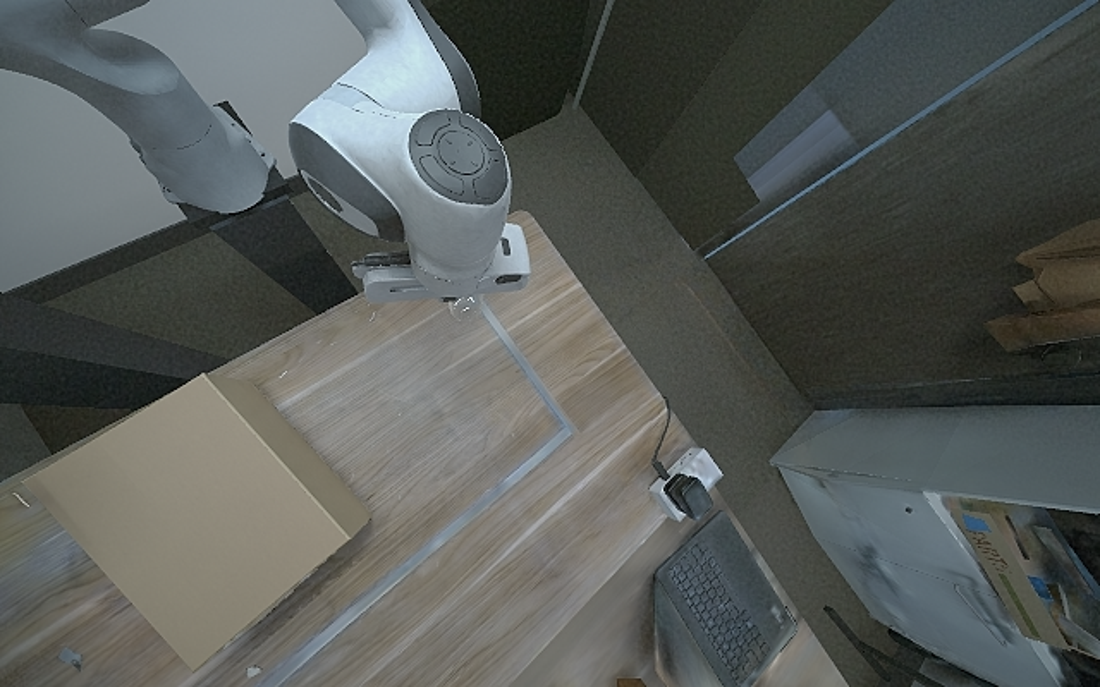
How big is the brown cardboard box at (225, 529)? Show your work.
Actual span ≈ 30.7 cm
Opposite edges: (127, 420), (286, 597)
Span in the image = √((286 − 127)² + (597 − 420)²) = 238 px
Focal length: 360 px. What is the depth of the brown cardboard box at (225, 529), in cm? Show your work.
Distance = focal length × actual span / span in the image = 360 × 30.7 / 238 = 46.4 cm
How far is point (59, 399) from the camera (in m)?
0.773
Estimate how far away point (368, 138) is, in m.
0.253
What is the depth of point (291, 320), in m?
1.444
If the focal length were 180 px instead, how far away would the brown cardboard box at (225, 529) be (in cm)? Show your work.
Distance = focal length × actual span / span in the image = 180 × 30.7 / 238 = 23.2 cm
